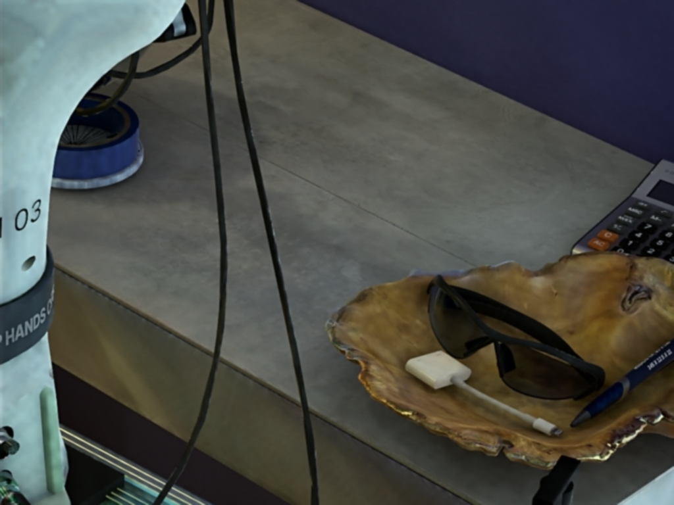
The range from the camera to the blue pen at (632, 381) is 179 centimeters.
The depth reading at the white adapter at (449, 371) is 179 centimeters.
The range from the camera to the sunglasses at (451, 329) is 180 centimeters.
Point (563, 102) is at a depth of 219 centimeters.
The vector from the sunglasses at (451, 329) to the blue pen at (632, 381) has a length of 12 centimeters.
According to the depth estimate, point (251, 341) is 185 centimeters from the camera.
